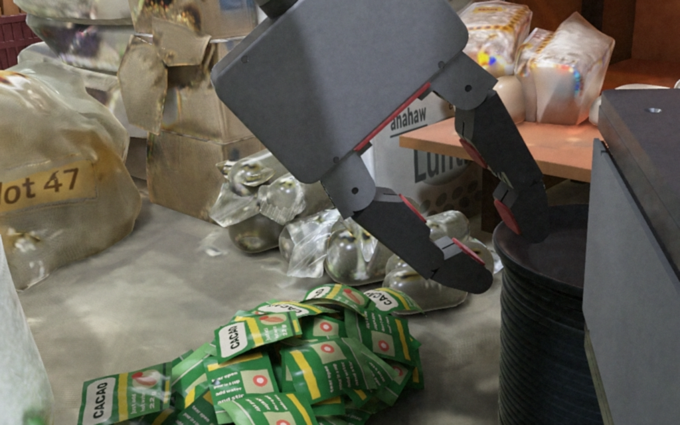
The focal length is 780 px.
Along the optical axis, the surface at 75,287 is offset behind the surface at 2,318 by 46.5 cm.
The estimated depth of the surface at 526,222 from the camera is 67.4 cm.
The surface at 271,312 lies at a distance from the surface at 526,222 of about 31.4 cm.
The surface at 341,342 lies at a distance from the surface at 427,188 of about 53.9 cm.
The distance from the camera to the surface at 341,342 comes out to 81.5 cm.
